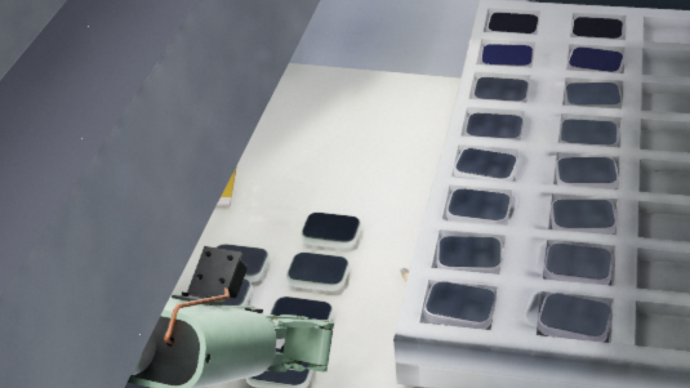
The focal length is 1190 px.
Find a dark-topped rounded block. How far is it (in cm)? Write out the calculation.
Pixel: (586, 322)
Endpoints: (539, 311), (609, 325)
Span in pixels = √((609 − 539)² + (325 − 311)²) = 71 px
Actual span ≈ 4.8 cm
Depth = focal length × actual span ÷ span in pixels = 1190 × 4.8 ÷ 71 = 80.5 cm
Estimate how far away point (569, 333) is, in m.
0.80
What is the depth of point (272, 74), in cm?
59.0
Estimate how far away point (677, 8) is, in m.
1.26
